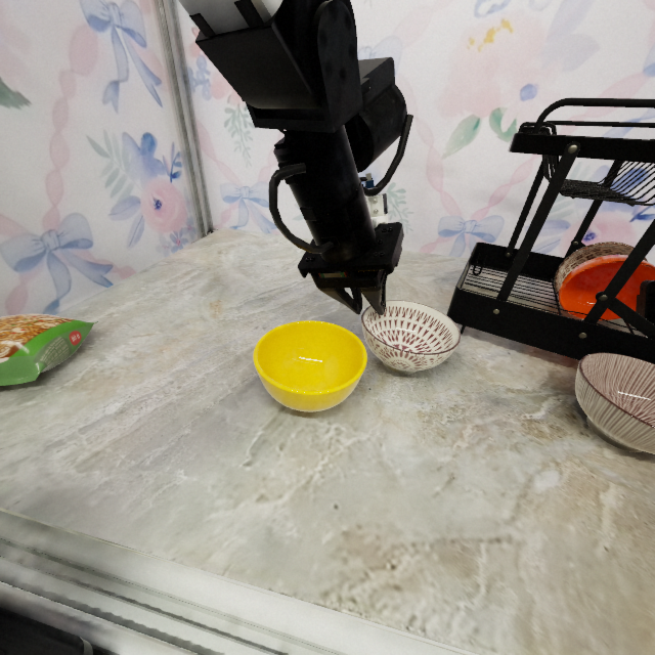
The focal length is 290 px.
Q: Say whether the white bowl located at (x=424, y=329) sits closer to the lens than the yellow bowl located at (x=293, y=378) does. Write 1 for yes and 0 for no.
A: 0
Q: How far off is the black dish rack located at (x=546, y=338) from whoever took this picture (mm)? Reply in plain English.
A: 366 mm from the camera.
Q: What is the true 3D distance from the black dish rack located at (x=546, y=338) to the yellow bowl located at (x=293, y=378) (mm)? Reply in plain English.
A: Somewhere around 321 mm.
Q: Need to know the nearer one: the spot at (x=409, y=428) or the spot at (x=508, y=582). Reply in plain English.
A: Should be the spot at (x=508, y=582).
Q: How far is the spot at (x=264, y=68) from where the picture was taken (mm)? Reply in plain English.
A: 168 mm, roughly.
Q: Report the depth value at the spot at (x=352, y=68). In mm, please. Reply in plain English.
A: About 181 mm from the camera.
Q: distance between the spot at (x=406, y=625) and the white bowl located at (x=424, y=329) (mm)? Reply in plain English.
A: Just about 287 mm.
